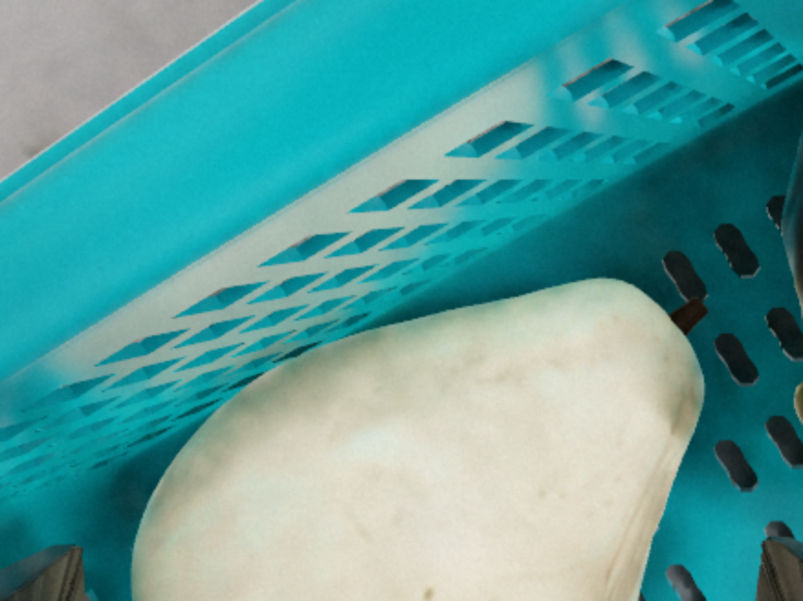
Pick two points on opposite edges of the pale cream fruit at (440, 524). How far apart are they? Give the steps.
Physical span ~ 6.6 cm
Opposite edges: (188, 441), (639, 590)
Span in pixels = sqrt((639 - 188)**2 + (590 - 441)**2) = 475 px
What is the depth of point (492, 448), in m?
0.16
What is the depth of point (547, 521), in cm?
15.9
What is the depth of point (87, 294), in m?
0.10
